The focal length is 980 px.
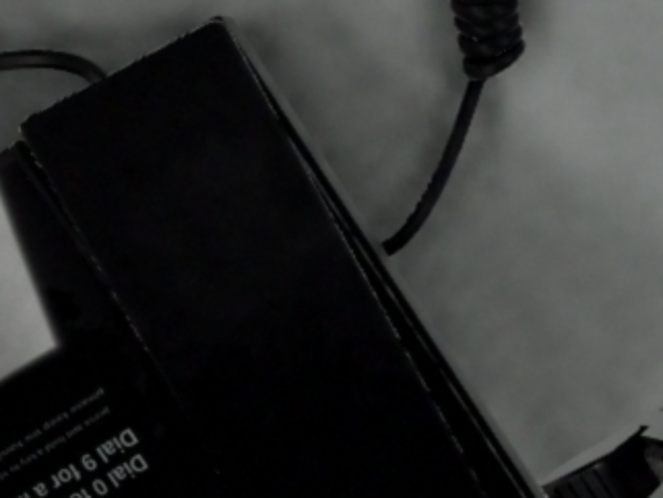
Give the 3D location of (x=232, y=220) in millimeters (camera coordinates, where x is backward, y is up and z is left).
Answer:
(-202, 6, 20)

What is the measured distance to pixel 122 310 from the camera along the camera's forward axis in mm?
213

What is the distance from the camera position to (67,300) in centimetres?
21.4

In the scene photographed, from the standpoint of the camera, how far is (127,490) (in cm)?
22.0

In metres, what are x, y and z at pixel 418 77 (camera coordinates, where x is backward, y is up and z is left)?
(-0.235, 0.042, -0.021)

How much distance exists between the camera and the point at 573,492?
0.635 feet

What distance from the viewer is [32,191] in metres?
0.210

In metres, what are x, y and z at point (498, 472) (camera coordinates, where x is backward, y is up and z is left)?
(-0.217, -0.049, -0.037)

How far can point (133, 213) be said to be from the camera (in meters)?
0.201

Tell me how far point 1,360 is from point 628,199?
0.159 metres

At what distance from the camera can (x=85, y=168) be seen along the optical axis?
0.658 feet

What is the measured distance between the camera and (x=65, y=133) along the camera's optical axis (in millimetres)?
200

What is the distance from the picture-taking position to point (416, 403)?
206 mm

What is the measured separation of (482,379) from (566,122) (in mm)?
82

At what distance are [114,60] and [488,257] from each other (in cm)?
10.8
